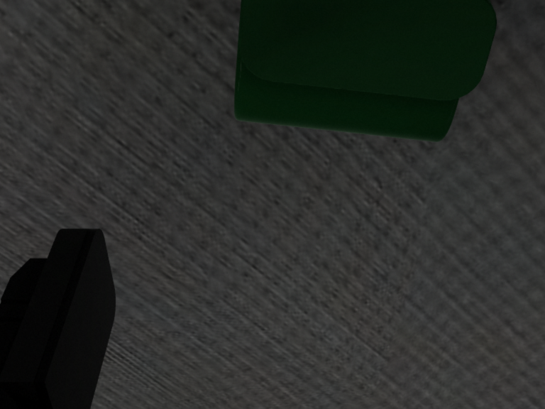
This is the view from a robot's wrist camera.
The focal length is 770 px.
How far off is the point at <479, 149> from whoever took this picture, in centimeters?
approximately 31.2 cm
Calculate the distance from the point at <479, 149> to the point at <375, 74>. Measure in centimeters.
approximately 13.7 cm
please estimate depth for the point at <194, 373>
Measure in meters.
approximately 0.402 m
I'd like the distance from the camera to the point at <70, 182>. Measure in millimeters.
approximately 333 mm
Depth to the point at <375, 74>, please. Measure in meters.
approximately 0.188 m
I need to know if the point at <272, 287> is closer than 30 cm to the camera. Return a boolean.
false
